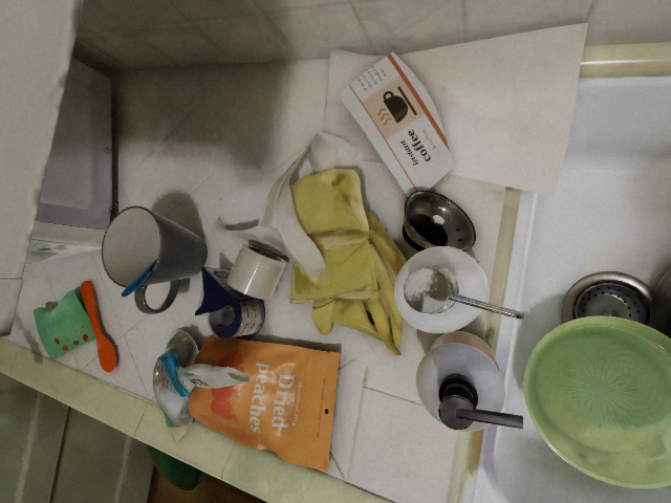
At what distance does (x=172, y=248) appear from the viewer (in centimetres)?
45.0

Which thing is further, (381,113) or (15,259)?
(381,113)

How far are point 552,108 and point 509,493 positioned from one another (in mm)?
408

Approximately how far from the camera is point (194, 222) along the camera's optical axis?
54.6cm

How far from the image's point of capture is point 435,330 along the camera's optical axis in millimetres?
290

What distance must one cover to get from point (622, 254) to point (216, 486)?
1647 mm

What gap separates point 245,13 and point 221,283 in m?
0.316

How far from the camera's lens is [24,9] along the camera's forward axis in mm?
120

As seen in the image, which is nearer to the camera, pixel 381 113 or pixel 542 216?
pixel 381 113

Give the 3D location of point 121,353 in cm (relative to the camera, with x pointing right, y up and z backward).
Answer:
(-32.6, -15.5, -57.1)

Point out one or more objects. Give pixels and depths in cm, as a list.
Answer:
- grey mug [125,242]: 48.7 cm
- yellow rubber gloves [363,287]: 38.2 cm
- printed packet [418,132]: 42.6 cm
- loose white strip [275,219]: 42.0 cm

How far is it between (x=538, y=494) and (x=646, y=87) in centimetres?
45.0

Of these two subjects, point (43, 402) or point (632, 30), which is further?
point (43, 402)

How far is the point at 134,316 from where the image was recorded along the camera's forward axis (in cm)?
56.9

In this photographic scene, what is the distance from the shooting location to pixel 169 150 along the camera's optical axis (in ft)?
1.905

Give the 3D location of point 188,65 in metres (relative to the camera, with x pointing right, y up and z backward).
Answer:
(-0.229, 0.290, -0.584)

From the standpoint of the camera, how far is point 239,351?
1.524 ft

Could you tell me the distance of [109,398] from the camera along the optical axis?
56.3 centimetres
